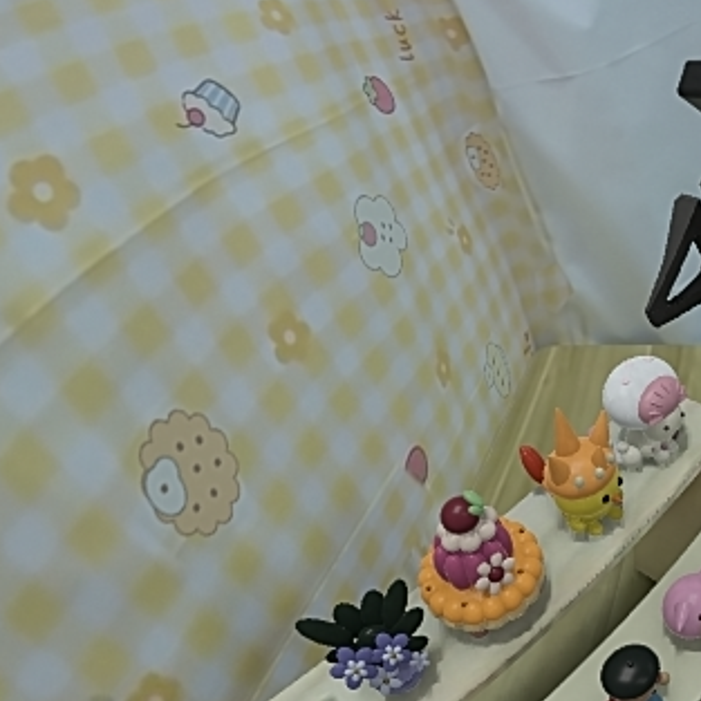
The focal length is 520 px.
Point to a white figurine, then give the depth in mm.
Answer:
[643, 410], 225 mm

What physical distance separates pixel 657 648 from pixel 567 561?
0.075 m

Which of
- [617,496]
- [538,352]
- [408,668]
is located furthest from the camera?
[538,352]

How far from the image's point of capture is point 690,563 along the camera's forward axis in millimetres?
229

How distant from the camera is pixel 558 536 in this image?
22.5 cm

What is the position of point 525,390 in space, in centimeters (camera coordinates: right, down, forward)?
(21.5, 4.5, 61.3)

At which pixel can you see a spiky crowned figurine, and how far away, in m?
(599,480), 0.203 m

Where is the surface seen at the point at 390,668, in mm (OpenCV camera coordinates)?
(14, 120, 169)

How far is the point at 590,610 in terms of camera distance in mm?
333

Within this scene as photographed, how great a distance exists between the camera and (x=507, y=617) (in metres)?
0.184

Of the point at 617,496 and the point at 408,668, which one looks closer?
the point at 408,668

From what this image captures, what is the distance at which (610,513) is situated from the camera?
8.60 inches

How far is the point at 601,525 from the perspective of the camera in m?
0.216

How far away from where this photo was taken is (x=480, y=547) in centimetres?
18.8

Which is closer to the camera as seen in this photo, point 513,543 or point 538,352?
point 513,543

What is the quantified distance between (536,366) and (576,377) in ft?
0.214

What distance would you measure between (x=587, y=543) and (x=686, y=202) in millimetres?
201

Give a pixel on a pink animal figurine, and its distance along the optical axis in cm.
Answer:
(693,599), 18.4 cm

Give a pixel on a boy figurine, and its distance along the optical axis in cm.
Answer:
[628,666], 15.6 cm

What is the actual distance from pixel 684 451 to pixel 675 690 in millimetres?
128

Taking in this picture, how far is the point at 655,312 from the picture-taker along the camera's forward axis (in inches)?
10.24
